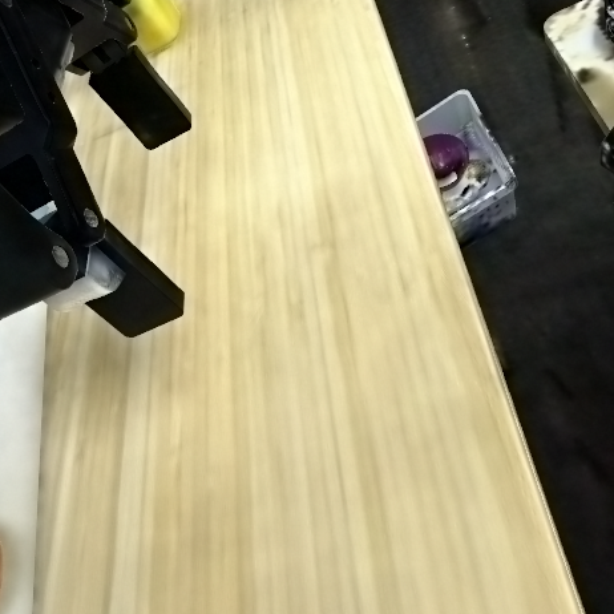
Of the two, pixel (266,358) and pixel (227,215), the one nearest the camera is pixel (266,358).
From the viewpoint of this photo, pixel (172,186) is 14.6 in away.
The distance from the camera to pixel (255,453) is 10.1 in.
